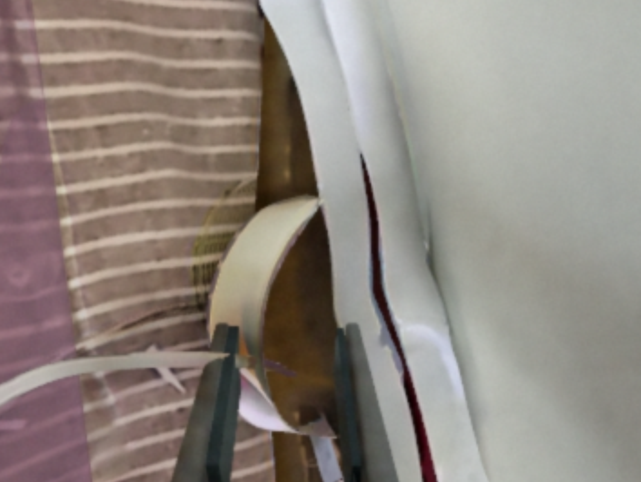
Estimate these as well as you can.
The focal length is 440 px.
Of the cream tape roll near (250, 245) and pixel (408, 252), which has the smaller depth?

cream tape roll near (250, 245)

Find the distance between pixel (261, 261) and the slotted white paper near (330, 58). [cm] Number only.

7.2

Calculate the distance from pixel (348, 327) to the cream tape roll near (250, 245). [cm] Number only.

4.1

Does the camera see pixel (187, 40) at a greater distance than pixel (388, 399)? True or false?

false

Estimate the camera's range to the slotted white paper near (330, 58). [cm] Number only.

14.7

